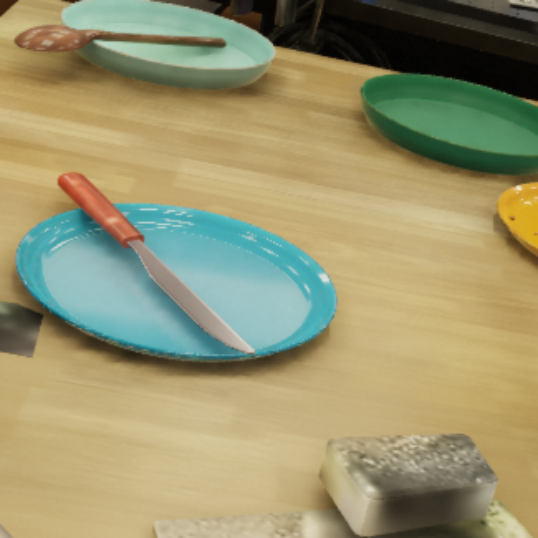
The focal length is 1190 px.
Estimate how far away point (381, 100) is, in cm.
104.6
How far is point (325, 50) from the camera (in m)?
1.775
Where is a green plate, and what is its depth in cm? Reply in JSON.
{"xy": [444, 108], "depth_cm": 106.9}
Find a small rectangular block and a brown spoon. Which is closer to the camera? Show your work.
Small rectangular block: pixel (451, 482), depth: about 50.3 cm
Brown spoon: pixel (48, 33), depth: about 91.5 cm
Depths: 50.3 < 91.5
Answer: small rectangular block
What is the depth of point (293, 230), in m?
0.768
